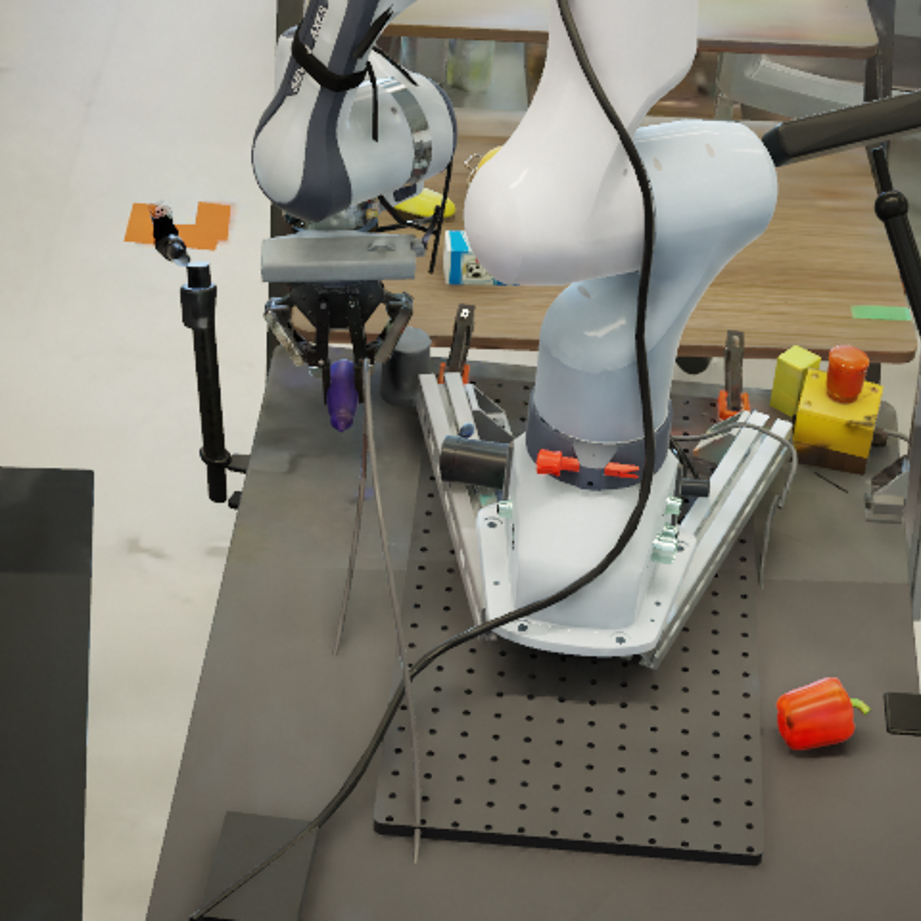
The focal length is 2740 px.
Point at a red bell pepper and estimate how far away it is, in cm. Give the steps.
Position in the image: (812, 708)
Opposite edges: (779, 730), (858, 700)
Size in pixels = √((858 - 779)² + (730 - 700)²) = 85 px
Physical size ≈ 7.0 cm
Distance = focal length · physical size / size in pixels = 2740 · 7.0 / 85 = 225.6 cm
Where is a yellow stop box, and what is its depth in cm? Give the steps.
Position in the image: (829, 415)
Opposite edges: (832, 469), (854, 347)
Size in pixels = √((854 - 832)² + (469 - 347)²) = 124 px
Physical size ≈ 11.6 cm
Distance = focal length · physical size / size in pixels = 2740 · 11.6 / 124 = 256.3 cm
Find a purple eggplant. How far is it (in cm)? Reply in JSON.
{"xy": [336, 405], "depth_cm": 247.0}
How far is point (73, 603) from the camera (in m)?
2.316
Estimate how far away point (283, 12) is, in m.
3.013
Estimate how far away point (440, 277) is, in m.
2.786
